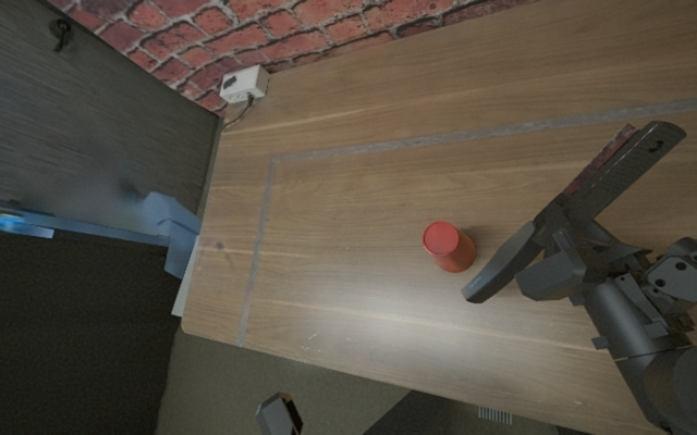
> Guess how far the white power outlet box at [242, 85] is from the lens. Roughly is fine.
88cm
> Is the red cup at [448, 240] set back farther from the camera than point [195, 295]? Answer yes or no.
no
> How much farther from the viewer is point [518, 411] than point [528, 272]? Roughly is fine.
19cm
> Tell me whether point [413, 373] is closer to the camera than point [566, 377]. Answer yes or no.
no
> Which is farther from the spot the photo was taken from, point [668, 401] or point [513, 160]?
point [513, 160]
> Estimate, in the real 3D scene, the distance from the white power outlet box at [242, 85] to the red cup at [448, 240]. Roughly is fine.
73cm
